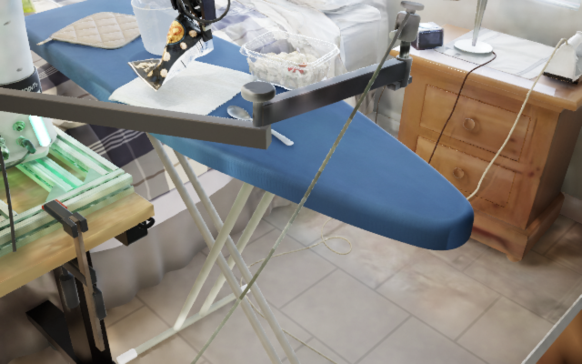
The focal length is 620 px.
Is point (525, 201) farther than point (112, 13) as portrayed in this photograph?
Yes

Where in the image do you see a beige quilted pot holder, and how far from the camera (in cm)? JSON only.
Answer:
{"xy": [115, 25], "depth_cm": 158.6}

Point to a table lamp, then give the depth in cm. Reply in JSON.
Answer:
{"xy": [464, 48], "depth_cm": 210.3}

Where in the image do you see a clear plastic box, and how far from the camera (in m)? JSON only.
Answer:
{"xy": [275, 44], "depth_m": 1.374}

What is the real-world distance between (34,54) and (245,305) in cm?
105.4

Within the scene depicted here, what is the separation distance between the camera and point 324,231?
236.3cm

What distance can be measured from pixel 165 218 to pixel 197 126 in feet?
4.261

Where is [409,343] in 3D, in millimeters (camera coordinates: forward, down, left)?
(1906, 499, -367)

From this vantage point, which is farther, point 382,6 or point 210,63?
point 382,6

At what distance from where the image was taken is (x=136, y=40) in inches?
60.18

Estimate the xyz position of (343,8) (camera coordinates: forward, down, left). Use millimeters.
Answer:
(2464, -692, -209)

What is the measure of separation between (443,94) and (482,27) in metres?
0.414

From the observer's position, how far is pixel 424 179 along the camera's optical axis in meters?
1.010

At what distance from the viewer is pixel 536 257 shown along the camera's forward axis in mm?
2258

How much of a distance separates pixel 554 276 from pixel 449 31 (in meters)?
0.972

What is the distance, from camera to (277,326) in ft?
5.086

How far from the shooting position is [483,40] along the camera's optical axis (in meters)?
2.242

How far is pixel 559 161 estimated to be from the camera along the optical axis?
216.0 cm

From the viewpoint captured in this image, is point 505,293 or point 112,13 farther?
point 505,293

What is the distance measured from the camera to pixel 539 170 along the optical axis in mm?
2028

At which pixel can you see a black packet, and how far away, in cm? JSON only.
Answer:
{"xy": [174, 63], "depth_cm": 123.9}
